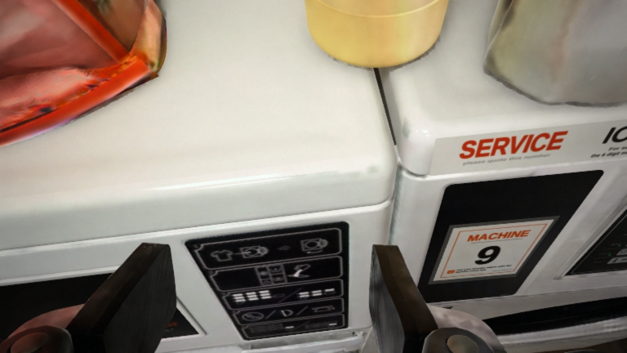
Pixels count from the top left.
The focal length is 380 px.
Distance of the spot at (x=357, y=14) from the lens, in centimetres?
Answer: Maybe 21.3 centimetres.
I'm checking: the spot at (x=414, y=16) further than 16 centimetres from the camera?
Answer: Yep.
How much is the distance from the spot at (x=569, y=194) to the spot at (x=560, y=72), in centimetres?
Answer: I'd say 11.7 centimetres.
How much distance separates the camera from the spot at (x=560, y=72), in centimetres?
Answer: 19.6 centimetres or so.
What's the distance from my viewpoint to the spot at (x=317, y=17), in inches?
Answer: Maybe 9.2 inches.
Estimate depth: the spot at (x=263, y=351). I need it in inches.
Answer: It's roughly 16.3 inches from the lens.
